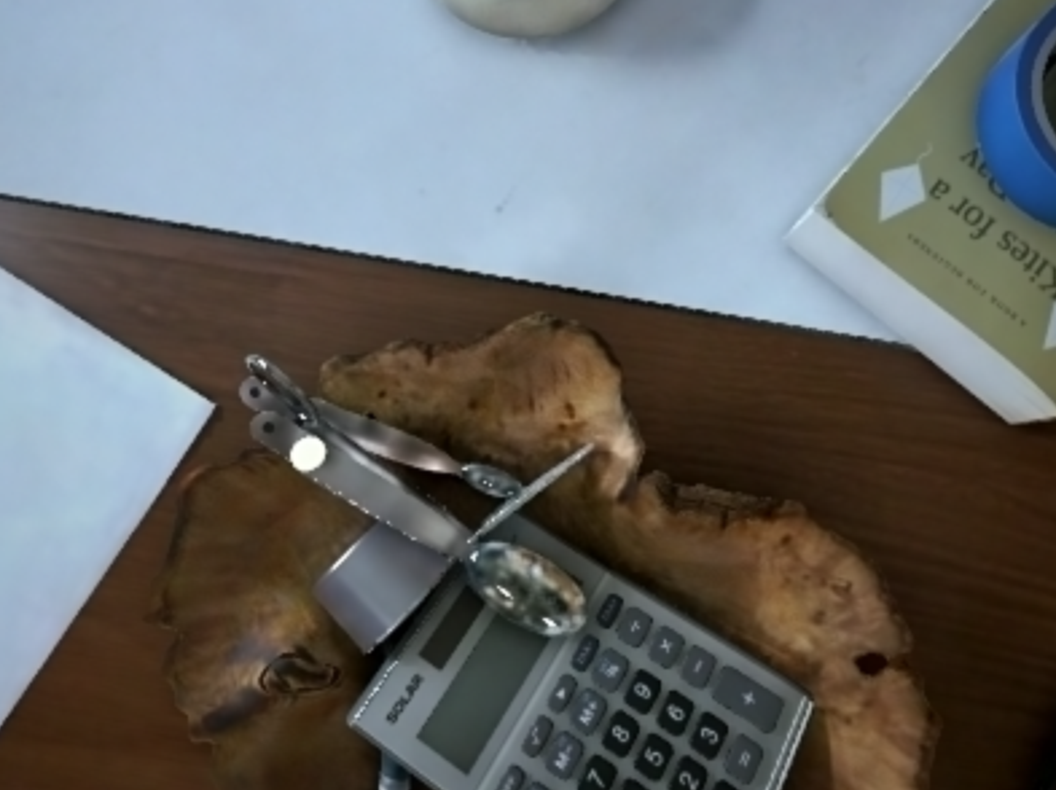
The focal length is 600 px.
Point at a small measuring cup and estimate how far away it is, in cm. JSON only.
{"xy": [382, 562], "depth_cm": 21.7}
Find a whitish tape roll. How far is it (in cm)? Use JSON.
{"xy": [517, 4], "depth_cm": 28.4}
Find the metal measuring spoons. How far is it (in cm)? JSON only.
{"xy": [525, 603], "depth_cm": 22.4}
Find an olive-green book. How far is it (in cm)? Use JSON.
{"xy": [912, 229], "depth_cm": 25.7}
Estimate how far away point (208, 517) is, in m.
0.243
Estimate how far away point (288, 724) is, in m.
0.229
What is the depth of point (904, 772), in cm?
21.6
